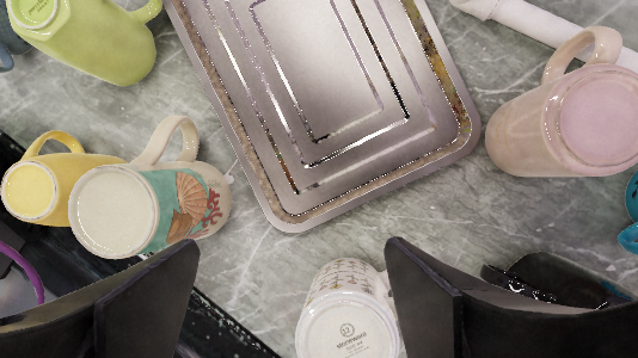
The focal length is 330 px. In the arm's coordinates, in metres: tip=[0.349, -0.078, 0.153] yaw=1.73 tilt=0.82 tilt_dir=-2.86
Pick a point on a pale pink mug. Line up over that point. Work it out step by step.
Pale pink mug: at (611, 134)
Spot straight below the gripper: (329, 197)
Gap right in the picture ≈ 0.222 m
Gap up in the picture ≈ 0.052 m
Picture right, in the arm's axes = (cos(yaw), sin(yaw)) = (cos(1.73), sin(1.73)) = (-0.159, 0.987)
Picture up, in the arm's axes = (-sin(yaw), cos(yaw)) = (-0.987, -0.159)
Move = gap right * picture right + gap up * picture up = 0.222 * (-0.159, 0.987) + 0.052 * (-0.987, -0.159) = (-0.087, 0.211) m
Goal = tip + move = (0.349, -0.078) + (-0.087, 0.211) = (0.262, 0.133) m
Length of the move = sqrt((-0.087)^2 + 0.211^2) = 0.228 m
Already lined up (within 0.02 m)? 0.228 >= 0.02, so no
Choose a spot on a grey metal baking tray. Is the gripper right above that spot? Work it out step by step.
Grey metal baking tray: at (385, 87)
Spot straight below the gripper: (329, 197)
Gap right in the picture ≈ 0.064 m
Gap up in the picture ≈ 0.122 m
Picture right, in the arm's axes = (cos(yaw), sin(yaw)) = (cos(1.73), sin(1.73)) = (-0.159, 0.987)
Picture up, in the arm's axes = (-sin(yaw), cos(yaw)) = (-0.987, -0.159)
Move = gap right * picture right + gap up * picture up = 0.064 * (-0.159, 0.987) + 0.122 * (-0.987, -0.159) = (-0.131, 0.044) m
Goal = tip + move = (0.349, -0.078) + (-0.131, 0.044) = (0.218, -0.034) m
Length of the move = sqrt((-0.131)^2 + 0.044^2) = 0.138 m
Lined up (within 0.02 m)? 0.138 >= 0.02, so no
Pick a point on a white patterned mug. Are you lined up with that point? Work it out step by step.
White patterned mug: at (354, 307)
Spot straight below the gripper: (329, 197)
Gap right in the picture ≈ 0.027 m
Gap up in the picture ≈ -0.082 m
Picture right, in the arm's axes = (cos(yaw), sin(yaw)) = (cos(1.73), sin(1.73)) = (-0.159, 0.987)
Picture up, in the arm's axes = (-sin(yaw), cos(yaw)) = (-0.987, -0.159)
Move = gap right * picture right + gap up * picture up = 0.027 * (-0.159, 0.987) + (-0.082) * (-0.987, -0.159) = (0.077, 0.040) m
Goal = tip + move = (0.349, -0.078) + (0.077, 0.040) = (0.426, -0.038) m
Length of the move = sqrt(0.077^2 + 0.040^2) = 0.087 m
Lined up (within 0.02 m)? 0.087 >= 0.02, so no
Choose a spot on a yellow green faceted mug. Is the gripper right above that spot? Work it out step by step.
Yellow green faceted mug: at (89, 32)
Spot straight below the gripper: (329, 197)
Gap right in the picture ≈ -0.212 m
Gap up in the picture ≈ 0.160 m
Picture right, in the arm's axes = (cos(yaw), sin(yaw)) = (cos(1.73), sin(1.73)) = (-0.159, 0.987)
Picture up, in the arm's axes = (-sin(yaw), cos(yaw)) = (-0.987, -0.159)
Move = gap right * picture right + gap up * picture up = -0.212 * (-0.159, 0.987) + 0.160 * (-0.987, -0.159) = (-0.124, -0.235) m
Goal = tip + move = (0.349, -0.078) + (-0.124, -0.235) = (0.225, -0.313) m
Length of the move = sqrt((-0.124)^2 + (-0.235)^2) = 0.266 m
Lined up (within 0.02 m)? 0.266 >= 0.02, so no
